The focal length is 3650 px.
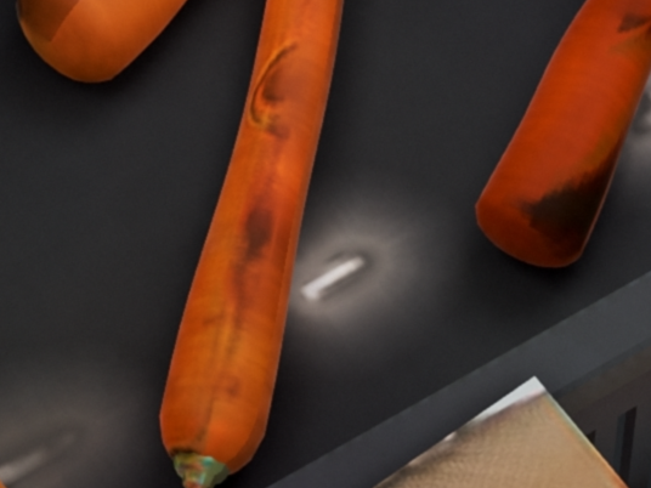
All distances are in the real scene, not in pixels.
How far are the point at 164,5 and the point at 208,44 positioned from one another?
0.03 meters

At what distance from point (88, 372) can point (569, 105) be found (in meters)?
0.18

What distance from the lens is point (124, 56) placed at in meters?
1.21

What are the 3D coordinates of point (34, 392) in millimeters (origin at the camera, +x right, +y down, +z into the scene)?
(-93, 48, 1174)

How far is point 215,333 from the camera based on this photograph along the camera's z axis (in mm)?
1141

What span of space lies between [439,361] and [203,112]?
0.12m

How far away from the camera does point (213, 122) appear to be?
122.6cm

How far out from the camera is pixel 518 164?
117.3 centimetres

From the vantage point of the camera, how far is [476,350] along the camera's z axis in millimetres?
1180

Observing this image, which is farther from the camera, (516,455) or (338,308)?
(338,308)

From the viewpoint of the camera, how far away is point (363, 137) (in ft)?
4.01

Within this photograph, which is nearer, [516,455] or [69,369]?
[516,455]

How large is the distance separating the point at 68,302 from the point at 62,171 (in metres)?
0.05

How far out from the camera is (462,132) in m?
1.22

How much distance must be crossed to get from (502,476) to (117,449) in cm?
29.6

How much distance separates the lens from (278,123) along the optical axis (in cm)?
118.9

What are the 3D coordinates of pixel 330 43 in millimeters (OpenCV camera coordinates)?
(2, -67, 1215)

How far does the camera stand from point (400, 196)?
121.1 centimetres

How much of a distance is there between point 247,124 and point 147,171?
43 mm

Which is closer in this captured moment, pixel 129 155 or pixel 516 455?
pixel 516 455

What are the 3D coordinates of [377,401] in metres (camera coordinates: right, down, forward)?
(0.017, 0.050, 1.171)
